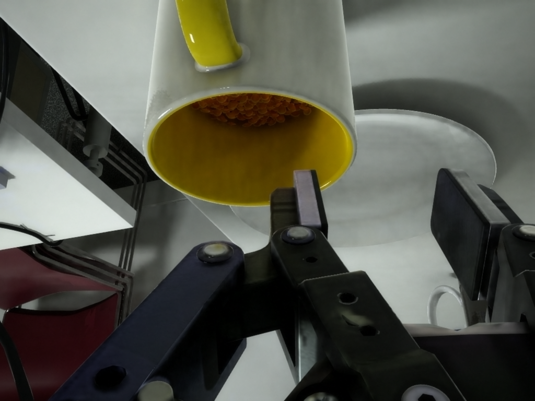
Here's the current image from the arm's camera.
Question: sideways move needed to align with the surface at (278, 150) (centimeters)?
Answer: left 2.7 centimeters

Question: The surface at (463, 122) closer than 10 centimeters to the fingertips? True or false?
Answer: false

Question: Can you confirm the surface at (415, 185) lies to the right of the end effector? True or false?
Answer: true

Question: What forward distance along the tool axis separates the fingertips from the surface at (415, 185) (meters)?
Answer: ~0.228 meters

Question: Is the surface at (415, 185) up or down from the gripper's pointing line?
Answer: down

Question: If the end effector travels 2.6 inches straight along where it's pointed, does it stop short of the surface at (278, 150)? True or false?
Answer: true

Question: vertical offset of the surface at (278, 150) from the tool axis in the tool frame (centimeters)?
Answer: down 1.9 centimeters

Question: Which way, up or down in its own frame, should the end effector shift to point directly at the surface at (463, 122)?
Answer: down

